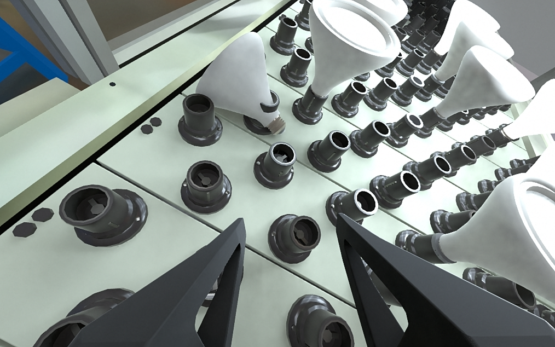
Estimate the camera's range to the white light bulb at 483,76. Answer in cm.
About 28.7 centimetres.
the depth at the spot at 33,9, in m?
Around 0.176 metres.
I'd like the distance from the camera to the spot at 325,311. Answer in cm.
It's about 18.7 centimetres away.
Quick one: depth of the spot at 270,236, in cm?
Somewhere near 22.6 centimetres.
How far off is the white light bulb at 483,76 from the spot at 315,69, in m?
Roughly 0.260 metres in a straight line.
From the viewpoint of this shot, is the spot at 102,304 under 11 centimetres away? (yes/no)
No
